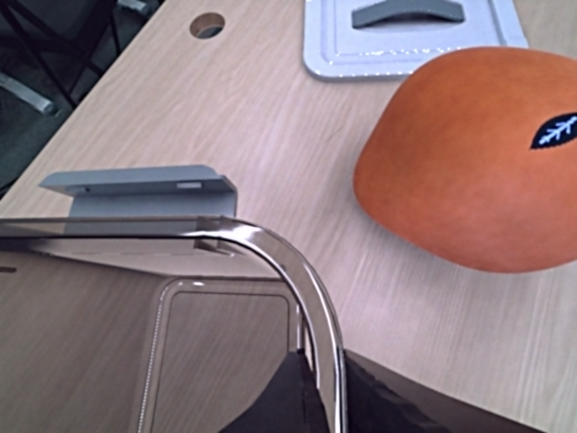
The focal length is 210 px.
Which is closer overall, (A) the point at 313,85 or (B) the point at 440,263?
(B) the point at 440,263

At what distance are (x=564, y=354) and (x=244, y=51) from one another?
423mm

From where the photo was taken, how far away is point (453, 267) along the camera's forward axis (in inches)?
7.17

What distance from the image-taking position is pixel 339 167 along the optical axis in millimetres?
215

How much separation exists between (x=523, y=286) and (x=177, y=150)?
34.9 cm

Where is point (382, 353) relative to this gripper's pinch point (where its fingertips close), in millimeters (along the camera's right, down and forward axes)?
(66, 63, 106)

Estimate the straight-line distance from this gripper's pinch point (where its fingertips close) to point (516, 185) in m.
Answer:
0.109

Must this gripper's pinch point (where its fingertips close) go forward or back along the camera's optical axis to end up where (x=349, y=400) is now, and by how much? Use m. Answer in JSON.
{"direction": "back", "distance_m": 0.017}

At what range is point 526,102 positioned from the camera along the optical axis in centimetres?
9.1

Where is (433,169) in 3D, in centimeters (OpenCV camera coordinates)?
(7.3, -2.4, 10.8)

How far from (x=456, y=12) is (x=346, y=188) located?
0.247 meters

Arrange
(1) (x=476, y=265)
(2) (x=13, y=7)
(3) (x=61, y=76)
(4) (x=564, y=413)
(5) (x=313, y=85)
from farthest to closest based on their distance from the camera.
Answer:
(3) (x=61, y=76)
(2) (x=13, y=7)
(5) (x=313, y=85)
(4) (x=564, y=413)
(1) (x=476, y=265)

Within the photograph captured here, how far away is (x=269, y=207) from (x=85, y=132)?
24.7 centimetres

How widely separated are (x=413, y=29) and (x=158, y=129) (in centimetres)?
31.9

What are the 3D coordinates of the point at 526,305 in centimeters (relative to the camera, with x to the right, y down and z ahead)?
(19.1, 7.1, 17.0)

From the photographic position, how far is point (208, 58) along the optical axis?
0.270m

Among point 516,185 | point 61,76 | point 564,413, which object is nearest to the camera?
point 516,185

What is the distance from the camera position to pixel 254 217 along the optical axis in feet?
0.685

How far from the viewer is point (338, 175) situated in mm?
213

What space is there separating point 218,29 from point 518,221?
1502mm

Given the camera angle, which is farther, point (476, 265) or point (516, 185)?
point (476, 265)

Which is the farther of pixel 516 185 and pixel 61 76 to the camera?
pixel 61 76

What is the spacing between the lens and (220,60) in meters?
0.268

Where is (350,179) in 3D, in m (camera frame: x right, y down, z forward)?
(0.061, -0.037, 0.211)

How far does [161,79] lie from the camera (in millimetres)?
268

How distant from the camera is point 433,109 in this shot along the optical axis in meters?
0.105

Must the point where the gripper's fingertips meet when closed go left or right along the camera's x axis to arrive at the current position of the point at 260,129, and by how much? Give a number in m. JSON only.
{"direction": "left", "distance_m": 0.041}
